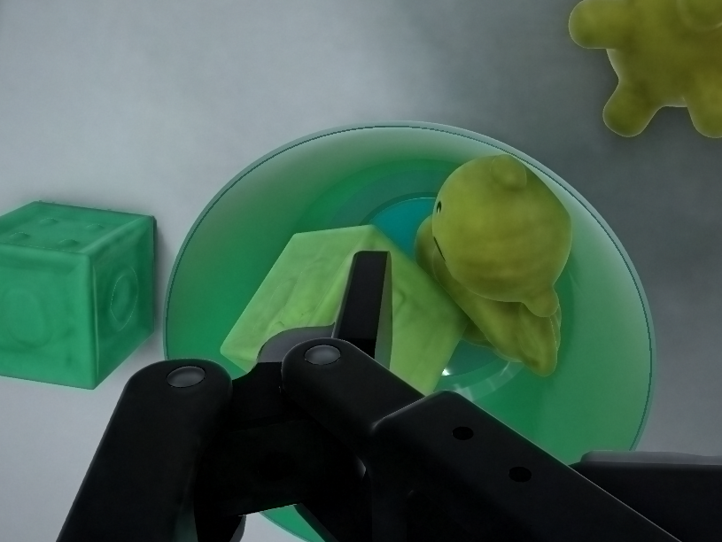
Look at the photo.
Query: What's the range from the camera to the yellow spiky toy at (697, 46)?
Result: 22.3cm
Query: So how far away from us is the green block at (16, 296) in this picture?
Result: 29.7cm
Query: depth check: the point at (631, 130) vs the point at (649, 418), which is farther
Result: the point at (649, 418)
